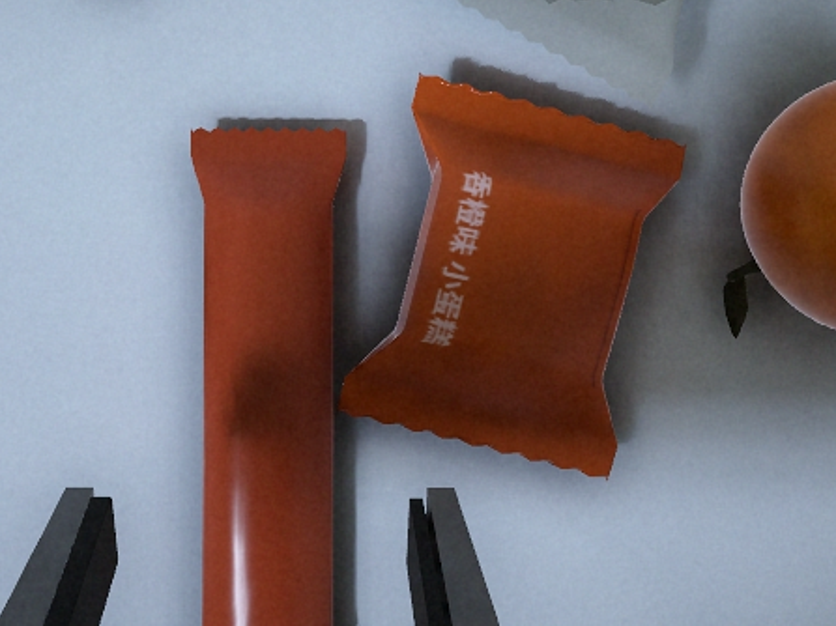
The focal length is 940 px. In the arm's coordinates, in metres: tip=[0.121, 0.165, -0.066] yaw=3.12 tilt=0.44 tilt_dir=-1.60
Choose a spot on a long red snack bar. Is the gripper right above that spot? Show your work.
Long red snack bar: at (247, 497)
Going straight down, the gripper lands at: (270, 491)
Offset right in the picture: about -0.005 m
Offset up in the picture: about -0.001 m
Picture right, in the arm's axes = (cos(yaw), sin(yaw)) = (cos(3.12), sin(3.12)) = (-1.000, 0.022)
Picture up, in the arm's axes = (-sin(yaw), cos(yaw)) = (-0.022, -1.000)
Move = offset right * picture right + offset up * picture up = -0.005 * (-1.000, 0.022) + (-0.001) * (-0.022, -1.000) = (0.005, 0.001) m
Goal = tip + move = (0.121, 0.165) + (0.005, 0.001) = (0.126, 0.166) m
Distance to move = sqrt(0.005^2 + 0.001^2) = 0.005 m
Lined up (within 0.02 m)? 0.005 < 0.02, so yes
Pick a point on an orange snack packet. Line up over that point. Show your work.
Orange snack packet: at (552, 279)
Going straight down, the gripper lands at: (270, 491)
Offset right in the picture: about 0.050 m
Offset up in the picture: about 0.039 m
Picture right, in the arm's axes = (cos(yaw), sin(yaw)) = (cos(3.12), sin(3.12)) = (-1.000, 0.022)
Picture up, in the arm's axes = (-sin(yaw), cos(yaw)) = (-0.022, -1.000)
Move = offset right * picture right + offset up * picture up = 0.050 * (-1.000, 0.022) + 0.039 * (-0.022, -1.000) = (-0.051, -0.038) m
Goal = tip + move = (0.121, 0.165) + (-0.051, -0.038) = (0.070, 0.127) m
Distance to move = sqrt((-0.051)^2 + (-0.038)^2) = 0.064 m
Lined up before the move (within 0.02 m)? 0.064 >= 0.02, so no
